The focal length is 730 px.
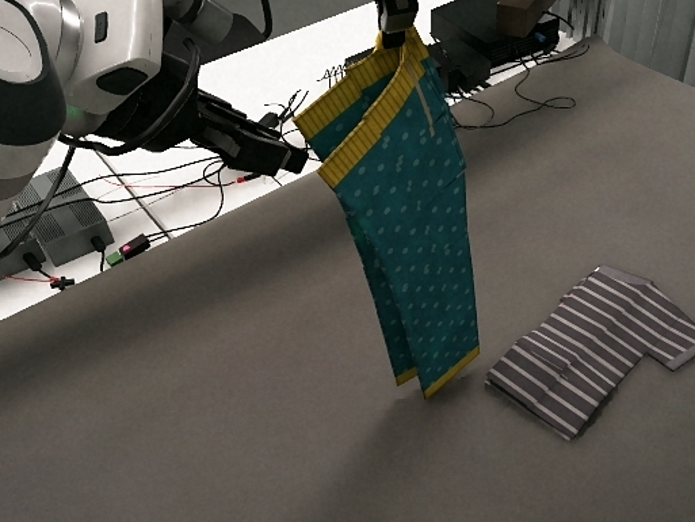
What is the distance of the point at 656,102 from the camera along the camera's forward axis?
1611 mm

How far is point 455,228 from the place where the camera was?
89.3 cm

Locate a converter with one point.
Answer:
(114, 259)

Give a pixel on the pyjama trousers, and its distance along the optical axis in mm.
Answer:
(374, 168), 748 mm

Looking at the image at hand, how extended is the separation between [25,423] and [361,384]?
0.509m

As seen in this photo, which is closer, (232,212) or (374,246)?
(374,246)

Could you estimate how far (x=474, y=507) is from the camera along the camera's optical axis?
94.2 centimetres

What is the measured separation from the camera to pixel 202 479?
39.98 inches

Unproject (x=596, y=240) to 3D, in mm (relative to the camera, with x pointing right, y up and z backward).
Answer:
(451, 37, -1294)

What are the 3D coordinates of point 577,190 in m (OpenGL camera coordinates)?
(0.452, 0.138, -1.404)

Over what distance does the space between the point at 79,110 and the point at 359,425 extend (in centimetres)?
68.9

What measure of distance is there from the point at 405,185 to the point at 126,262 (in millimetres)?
755

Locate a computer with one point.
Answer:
(477,16)

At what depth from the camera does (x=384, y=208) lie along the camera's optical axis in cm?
79.0

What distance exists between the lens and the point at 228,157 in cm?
54.7

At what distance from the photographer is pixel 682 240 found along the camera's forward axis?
127.2 cm

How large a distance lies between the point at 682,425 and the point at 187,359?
750mm

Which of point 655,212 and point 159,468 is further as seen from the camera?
point 655,212

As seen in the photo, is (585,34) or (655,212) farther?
(585,34)

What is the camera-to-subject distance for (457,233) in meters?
0.900
